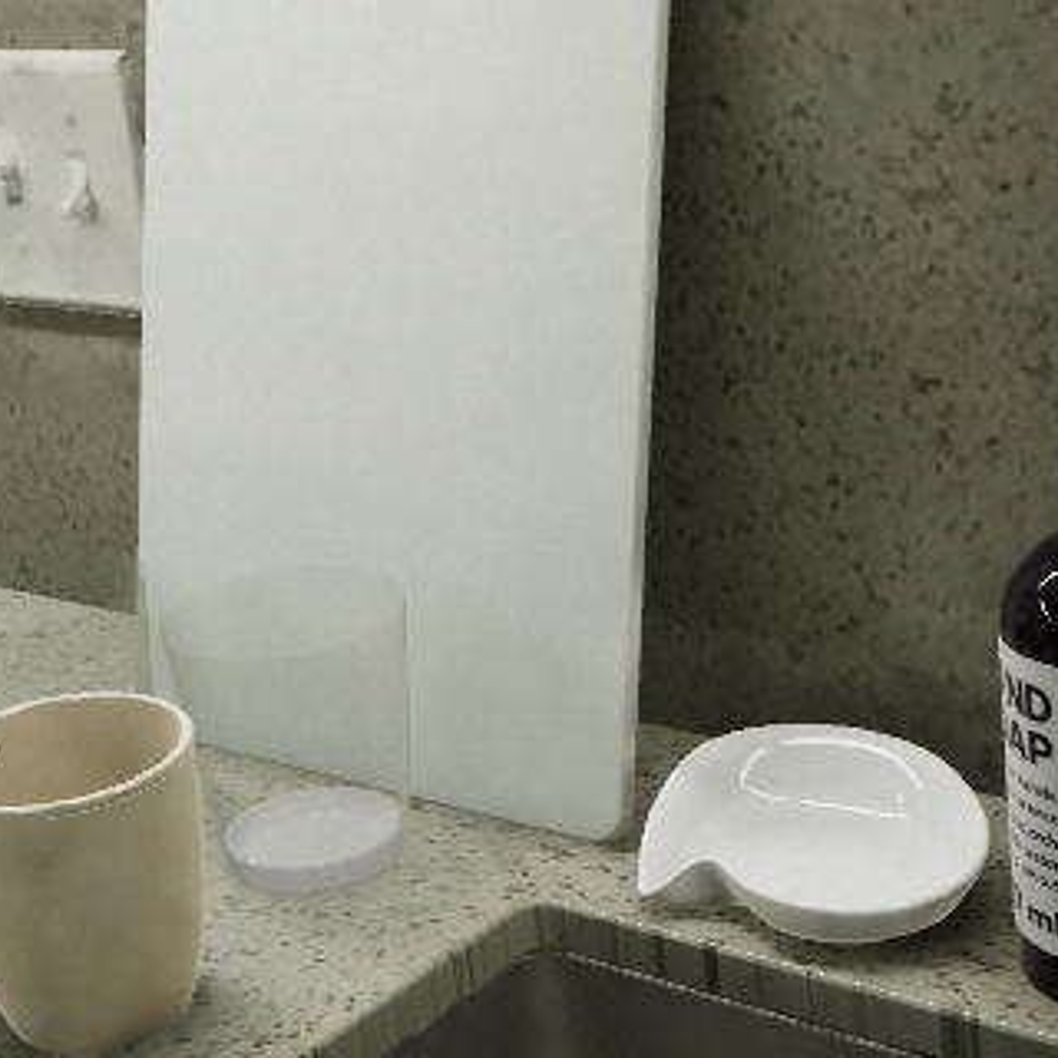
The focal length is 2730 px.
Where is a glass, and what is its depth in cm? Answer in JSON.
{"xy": [249, 692], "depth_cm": 94.7}
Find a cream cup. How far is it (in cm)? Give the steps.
Pixel: (87, 778)
Opposite edges: (42, 701), (128, 1047)
Apparent span = sqrt((128 - 42)**2 + (1047 - 701)**2) = 357 px
True span ~ 12.2 cm
Depth = focal length * true span / apparent span = 2730 * 12.2 / 357 = 93.3 cm
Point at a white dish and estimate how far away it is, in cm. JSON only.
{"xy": [884, 844], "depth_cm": 94.8}
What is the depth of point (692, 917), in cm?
92.7
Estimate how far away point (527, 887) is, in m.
0.96
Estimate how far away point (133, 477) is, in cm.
124.3
